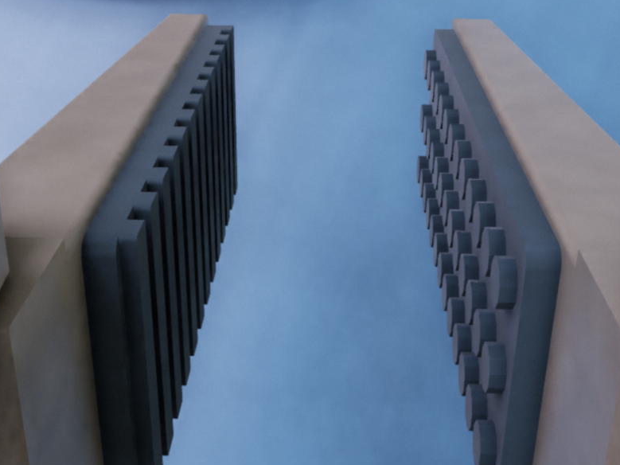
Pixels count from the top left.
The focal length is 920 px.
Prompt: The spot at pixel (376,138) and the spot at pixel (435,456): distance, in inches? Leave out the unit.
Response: 1.9

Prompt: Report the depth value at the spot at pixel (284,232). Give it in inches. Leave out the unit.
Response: 5.4

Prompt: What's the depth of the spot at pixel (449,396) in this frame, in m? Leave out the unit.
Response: 0.131

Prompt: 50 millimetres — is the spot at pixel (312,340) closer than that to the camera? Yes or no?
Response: No.

